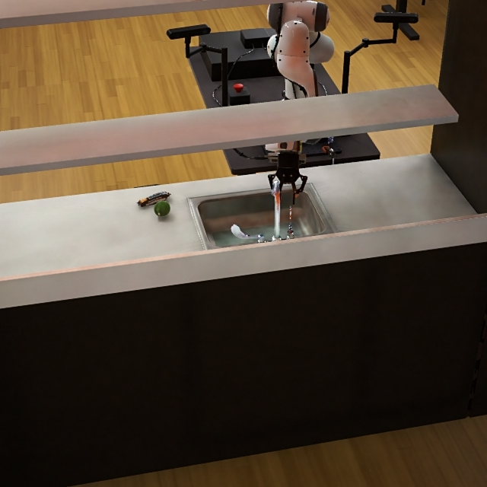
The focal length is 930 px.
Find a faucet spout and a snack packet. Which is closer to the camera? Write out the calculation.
Faucet spout: pixel (275, 186), depth ≈ 305.2 cm
Snack packet: pixel (151, 202), depth ≈ 340.3 cm
Depths: 305.2 < 340.3
Closer: faucet spout
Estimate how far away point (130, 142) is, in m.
2.757
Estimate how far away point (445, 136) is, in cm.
354.6
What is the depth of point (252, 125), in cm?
283.9
